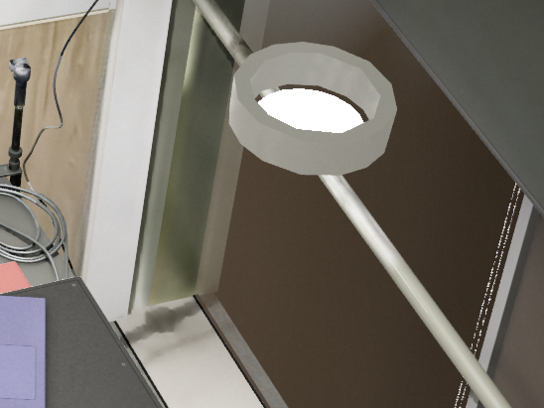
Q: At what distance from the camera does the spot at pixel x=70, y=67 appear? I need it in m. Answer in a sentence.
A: The camera is separated from the spot at pixel x=70, y=67 by 5.16 metres.
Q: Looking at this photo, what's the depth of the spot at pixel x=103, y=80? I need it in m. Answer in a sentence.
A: The picture puts the spot at pixel x=103, y=80 at a depth of 5.23 metres.
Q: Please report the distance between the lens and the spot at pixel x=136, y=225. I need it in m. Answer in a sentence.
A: In camera coordinates, the spot at pixel x=136, y=225 has a depth of 5.55 metres.
